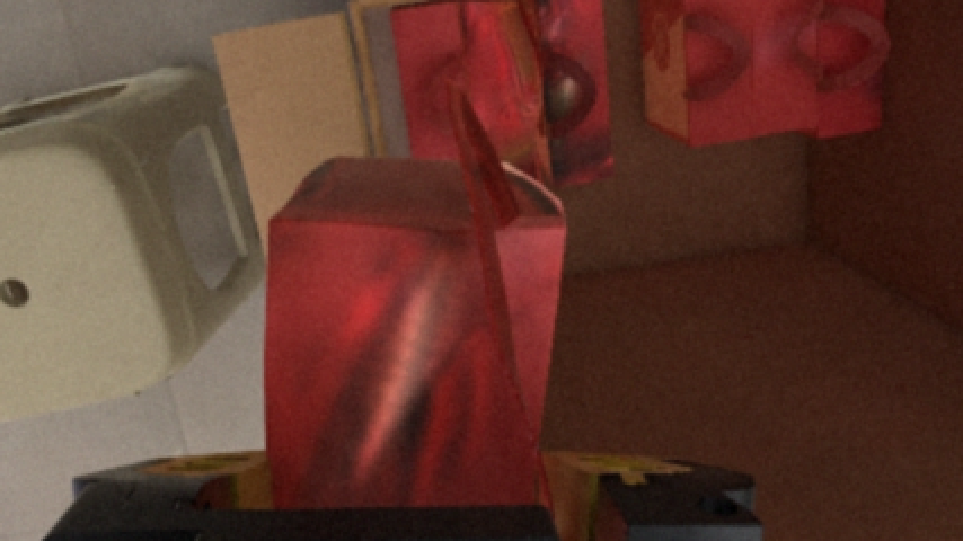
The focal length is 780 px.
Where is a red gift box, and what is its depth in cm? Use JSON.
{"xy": [413, 420], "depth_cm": 16.1}
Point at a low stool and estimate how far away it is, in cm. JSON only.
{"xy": [89, 282], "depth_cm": 58.1}
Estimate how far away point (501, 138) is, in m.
0.705
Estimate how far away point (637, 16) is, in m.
0.800
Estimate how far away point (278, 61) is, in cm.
37.0
